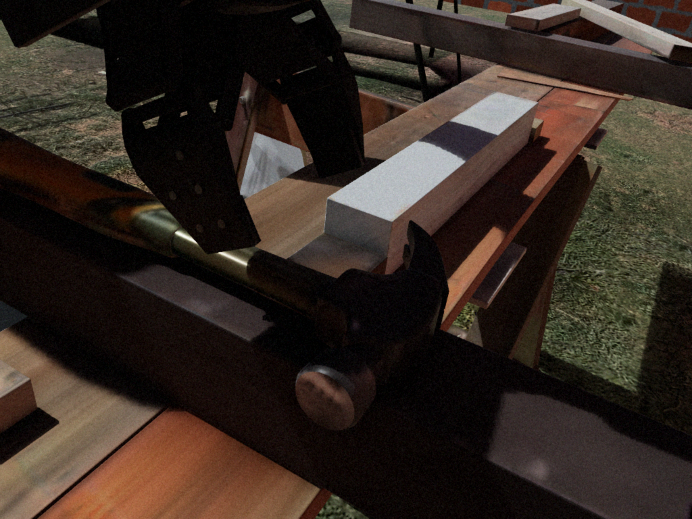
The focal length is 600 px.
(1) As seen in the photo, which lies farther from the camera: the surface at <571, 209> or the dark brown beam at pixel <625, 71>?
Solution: the dark brown beam at pixel <625, 71>
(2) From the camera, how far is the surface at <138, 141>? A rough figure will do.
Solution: ~23cm
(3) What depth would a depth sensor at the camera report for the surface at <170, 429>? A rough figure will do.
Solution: ~31cm
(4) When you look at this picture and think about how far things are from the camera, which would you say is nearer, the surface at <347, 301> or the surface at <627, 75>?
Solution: the surface at <347, 301>
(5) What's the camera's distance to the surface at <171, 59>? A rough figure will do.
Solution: ~21cm
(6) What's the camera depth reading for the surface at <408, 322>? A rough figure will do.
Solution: ~25cm
